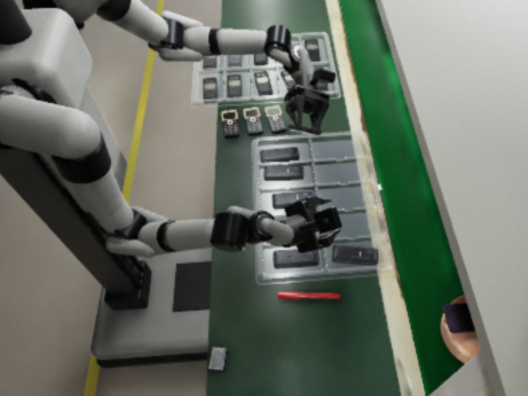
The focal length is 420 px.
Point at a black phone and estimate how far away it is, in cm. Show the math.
Location: (277, 175)
Endpoints: (263, 173), (304, 173)
Span in pixels = 304 - 263 = 41 px
Physical span ≈ 11.0 cm
Distance from the camera = focal length * physical span / span in pixels = 420 * 11.0 / 41 = 112.7 cm
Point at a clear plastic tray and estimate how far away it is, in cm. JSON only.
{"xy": [341, 170], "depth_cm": 116.1}
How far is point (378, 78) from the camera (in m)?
1.373
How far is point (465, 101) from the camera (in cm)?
53.7
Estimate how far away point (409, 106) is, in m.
0.553
